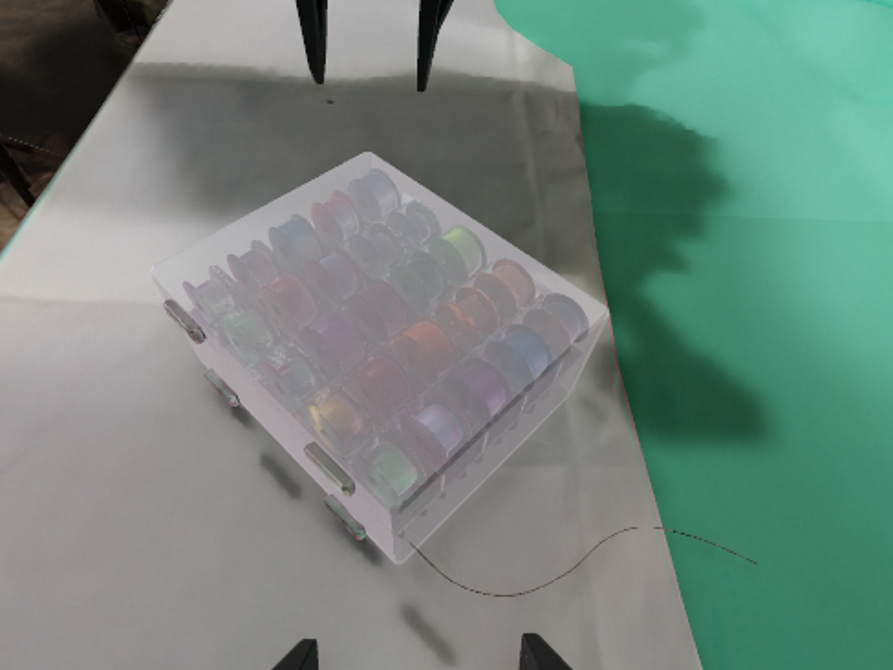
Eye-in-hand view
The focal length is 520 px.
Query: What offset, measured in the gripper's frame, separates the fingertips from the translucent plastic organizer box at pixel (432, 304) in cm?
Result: right 0.3, up 6.0 and forward 8.4
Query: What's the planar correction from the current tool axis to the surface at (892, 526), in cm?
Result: right 17.0 and down 2.0
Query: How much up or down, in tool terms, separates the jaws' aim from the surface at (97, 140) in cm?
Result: up 13.1
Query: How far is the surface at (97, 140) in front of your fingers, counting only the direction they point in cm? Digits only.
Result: 23.5
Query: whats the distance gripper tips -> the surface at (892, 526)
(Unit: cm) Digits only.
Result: 19.0
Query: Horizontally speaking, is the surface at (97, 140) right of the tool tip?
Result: no
